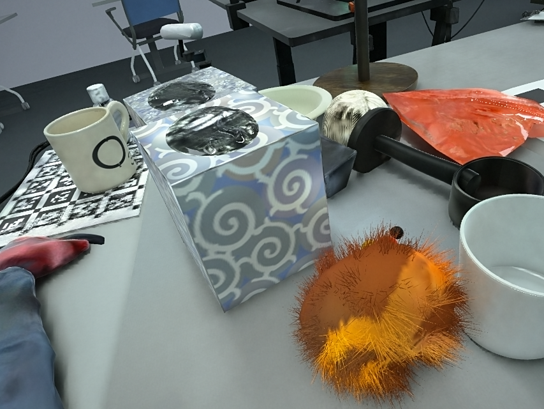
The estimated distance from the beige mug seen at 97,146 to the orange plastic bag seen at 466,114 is 17.9 inches.
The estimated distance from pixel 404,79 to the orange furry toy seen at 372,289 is 19.3 inches.
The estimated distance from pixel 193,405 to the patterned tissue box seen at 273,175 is 6.5 inches.
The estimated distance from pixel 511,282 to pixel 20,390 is 14.1 inches.
